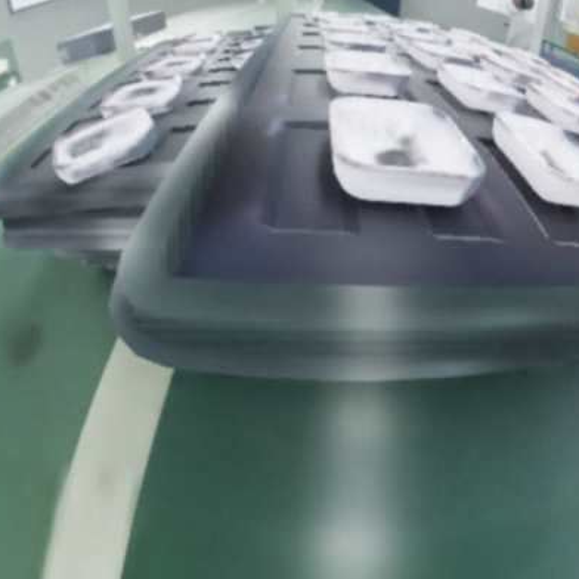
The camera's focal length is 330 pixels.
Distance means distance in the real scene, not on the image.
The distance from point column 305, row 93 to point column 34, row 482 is 229 mm.
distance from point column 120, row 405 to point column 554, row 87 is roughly 341 mm
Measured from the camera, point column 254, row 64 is 130 mm away.
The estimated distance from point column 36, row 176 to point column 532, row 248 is 179 mm.
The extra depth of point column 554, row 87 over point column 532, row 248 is 91 mm.
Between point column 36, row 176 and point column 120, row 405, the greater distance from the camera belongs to point column 120, row 405.
